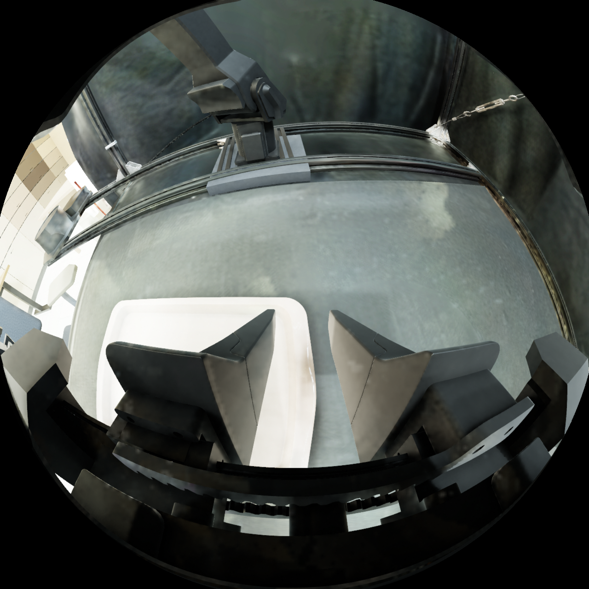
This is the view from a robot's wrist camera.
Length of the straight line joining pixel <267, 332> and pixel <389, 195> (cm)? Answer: About 24.5cm
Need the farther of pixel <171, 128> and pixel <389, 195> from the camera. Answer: Pixel <171, 128>
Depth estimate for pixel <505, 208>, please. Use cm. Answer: About 21.9cm
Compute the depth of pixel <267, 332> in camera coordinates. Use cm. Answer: About 8.3cm
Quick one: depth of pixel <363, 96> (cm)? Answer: About 28.2cm
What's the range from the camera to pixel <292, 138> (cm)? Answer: About 29.0cm
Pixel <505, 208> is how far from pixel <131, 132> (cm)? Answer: About 77.5cm
